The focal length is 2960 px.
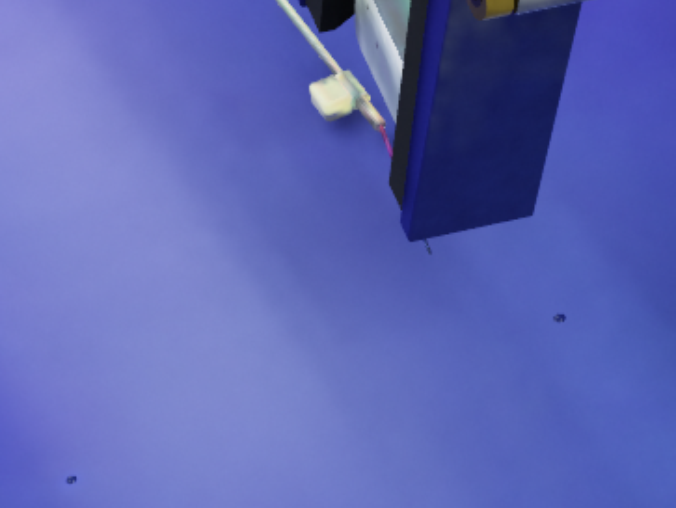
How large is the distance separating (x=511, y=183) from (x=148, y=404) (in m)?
0.086

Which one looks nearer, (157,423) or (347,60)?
(157,423)

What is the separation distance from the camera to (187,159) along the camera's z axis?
55.8cm

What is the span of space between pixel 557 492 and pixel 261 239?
0.274 ft

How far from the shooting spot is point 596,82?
557 mm

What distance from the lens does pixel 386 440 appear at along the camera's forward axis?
502 mm

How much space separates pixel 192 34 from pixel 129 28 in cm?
1.3

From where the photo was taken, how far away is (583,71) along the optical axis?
56.0cm

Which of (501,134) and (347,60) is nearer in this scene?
(501,134)

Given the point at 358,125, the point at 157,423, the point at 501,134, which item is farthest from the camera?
the point at 358,125

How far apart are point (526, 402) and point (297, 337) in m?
0.045

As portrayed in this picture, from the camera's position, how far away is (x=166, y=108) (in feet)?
1.868

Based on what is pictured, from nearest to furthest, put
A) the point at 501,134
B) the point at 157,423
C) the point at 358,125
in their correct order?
the point at 501,134 < the point at 157,423 < the point at 358,125

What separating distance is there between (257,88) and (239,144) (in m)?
0.016

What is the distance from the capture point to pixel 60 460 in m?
0.509

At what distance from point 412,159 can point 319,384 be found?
6.7 cm

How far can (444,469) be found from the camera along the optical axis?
0.495 m

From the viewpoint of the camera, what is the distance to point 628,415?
0.498 meters

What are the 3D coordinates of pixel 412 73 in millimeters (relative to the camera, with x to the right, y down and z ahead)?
(11, -28, 453)

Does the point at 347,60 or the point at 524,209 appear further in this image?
the point at 347,60

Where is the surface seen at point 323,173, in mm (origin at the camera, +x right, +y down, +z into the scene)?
(-3, -15, 550)

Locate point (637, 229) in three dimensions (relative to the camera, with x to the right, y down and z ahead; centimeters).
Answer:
(5.4, -0.4, 52.9)

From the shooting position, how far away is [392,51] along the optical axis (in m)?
0.484
